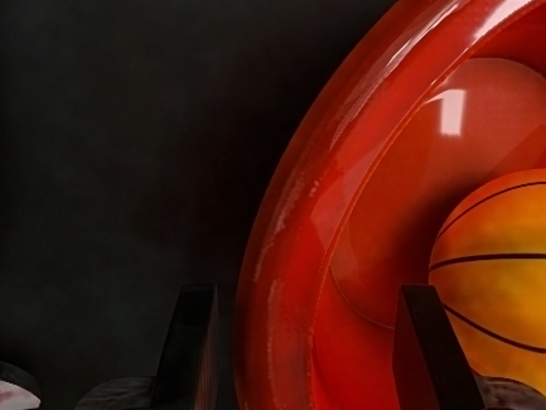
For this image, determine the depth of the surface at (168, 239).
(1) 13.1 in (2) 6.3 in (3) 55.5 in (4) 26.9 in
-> 2
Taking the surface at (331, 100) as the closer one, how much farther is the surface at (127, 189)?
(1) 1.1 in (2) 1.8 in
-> 2
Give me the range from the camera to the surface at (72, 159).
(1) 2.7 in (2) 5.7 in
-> 2
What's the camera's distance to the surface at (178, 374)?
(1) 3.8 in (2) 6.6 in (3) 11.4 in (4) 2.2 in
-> 1
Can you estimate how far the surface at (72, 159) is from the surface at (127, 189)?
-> 0.6 in
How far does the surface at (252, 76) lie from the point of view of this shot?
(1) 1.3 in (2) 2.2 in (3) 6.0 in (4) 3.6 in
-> 3
